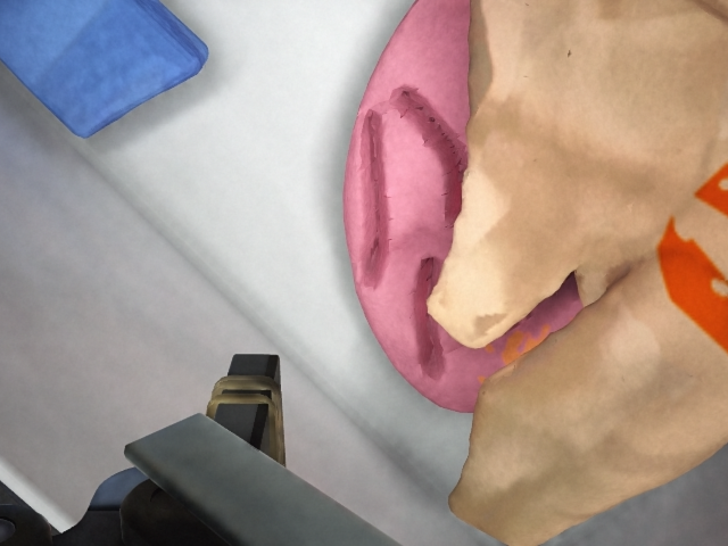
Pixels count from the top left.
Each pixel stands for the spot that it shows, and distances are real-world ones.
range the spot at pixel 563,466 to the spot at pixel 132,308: 14.7 centimetres.
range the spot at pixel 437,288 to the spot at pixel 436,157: 4.4 centimetres.
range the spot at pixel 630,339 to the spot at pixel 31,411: 17.2 centimetres.
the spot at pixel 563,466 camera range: 32.8 centimetres.
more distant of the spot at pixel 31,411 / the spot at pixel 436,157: The spot at pixel 436,157.
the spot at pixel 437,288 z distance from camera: 34.3 centimetres.
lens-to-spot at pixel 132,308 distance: 34.3 centimetres.
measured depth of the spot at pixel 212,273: 39.8 centimetres.
